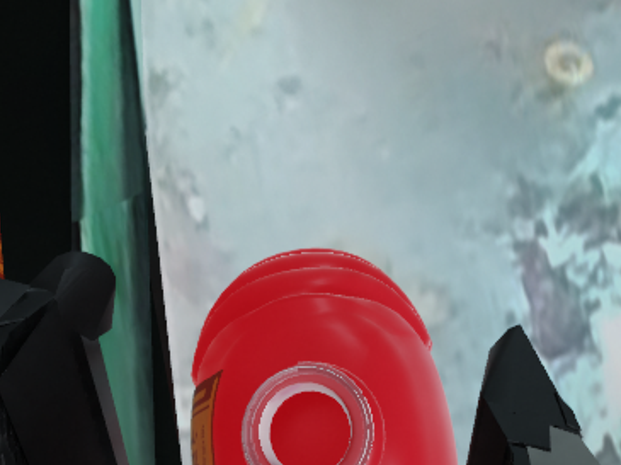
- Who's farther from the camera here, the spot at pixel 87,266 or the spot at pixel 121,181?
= spot at pixel 121,181
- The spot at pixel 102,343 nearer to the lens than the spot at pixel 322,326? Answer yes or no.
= no
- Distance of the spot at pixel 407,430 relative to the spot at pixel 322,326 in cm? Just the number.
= 3.2
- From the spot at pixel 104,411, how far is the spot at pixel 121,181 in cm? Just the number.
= 21.6
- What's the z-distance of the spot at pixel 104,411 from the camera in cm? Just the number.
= 9.4
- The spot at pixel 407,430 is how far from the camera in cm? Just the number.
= 12.8
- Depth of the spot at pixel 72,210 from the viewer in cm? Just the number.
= 28.9
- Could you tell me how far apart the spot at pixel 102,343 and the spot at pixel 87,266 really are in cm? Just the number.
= 19.6
